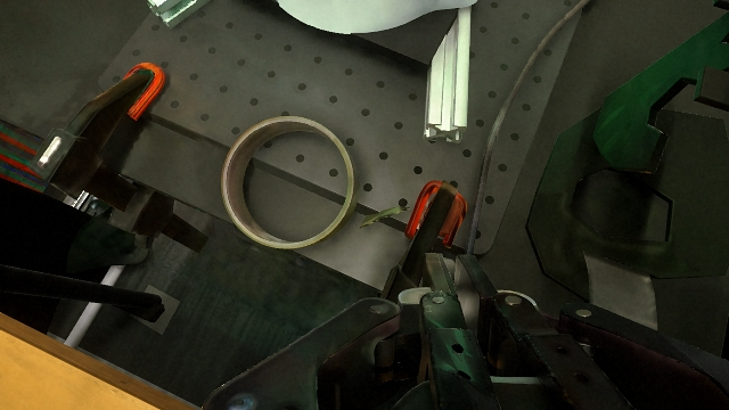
[request] My fingers vs the wide hollow ring at (234, 178): how far apart, left to right?
A. right by 12 centimetres
B. left by 12 centimetres
[reply] B
[request] how far is the wide hollow ring at (234, 178) in front of gripper along the direction its pointing
A. 10 centimetres
B. 33 centimetres
C. 18 centimetres
[reply] A
